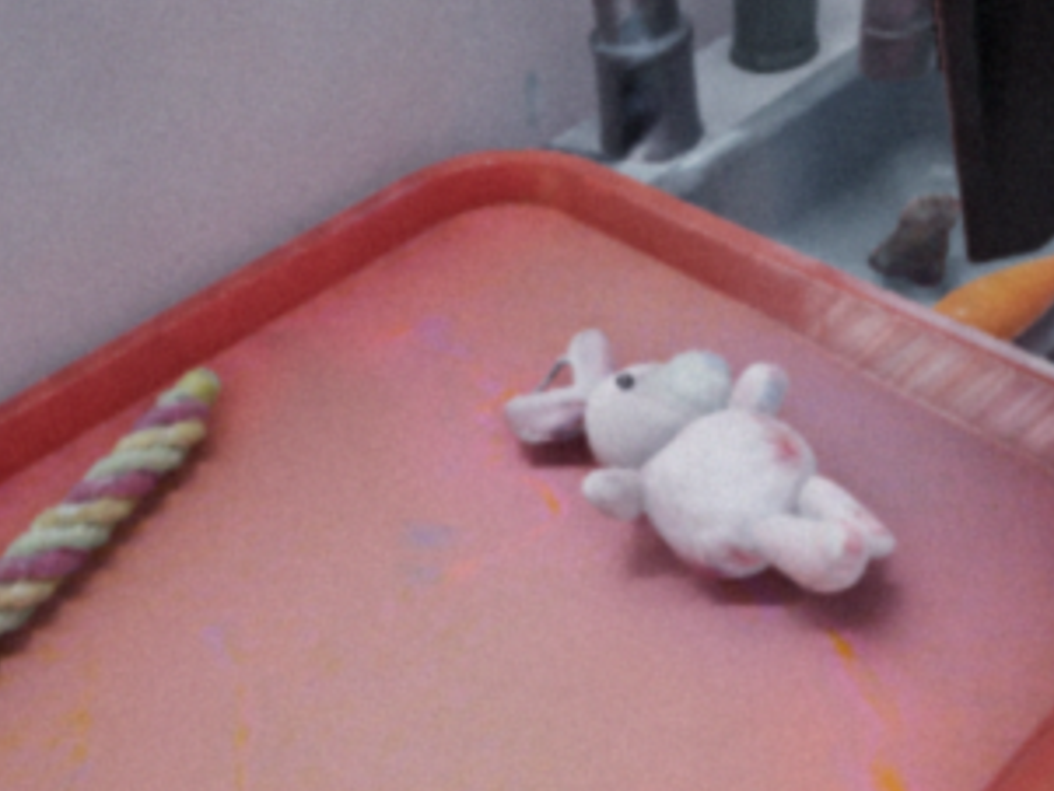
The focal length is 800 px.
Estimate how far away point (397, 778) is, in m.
0.177
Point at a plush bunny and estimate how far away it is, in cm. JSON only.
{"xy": [723, 512], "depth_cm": 17.4}
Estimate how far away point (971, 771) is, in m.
0.159
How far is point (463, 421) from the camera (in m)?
0.245
